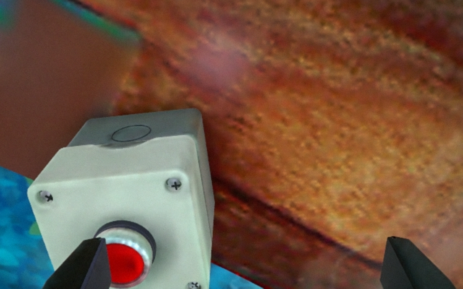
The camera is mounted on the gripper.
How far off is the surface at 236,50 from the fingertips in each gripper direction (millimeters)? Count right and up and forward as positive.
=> -3, 45, 104
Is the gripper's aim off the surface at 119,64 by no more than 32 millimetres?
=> No.
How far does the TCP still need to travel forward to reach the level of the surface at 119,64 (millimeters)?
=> 104
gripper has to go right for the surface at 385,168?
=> Yes.
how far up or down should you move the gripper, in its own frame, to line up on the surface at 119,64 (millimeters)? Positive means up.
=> 37
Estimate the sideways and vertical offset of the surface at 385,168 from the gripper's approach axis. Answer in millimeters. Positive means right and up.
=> 92, -30
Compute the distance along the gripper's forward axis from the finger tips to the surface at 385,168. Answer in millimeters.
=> 103
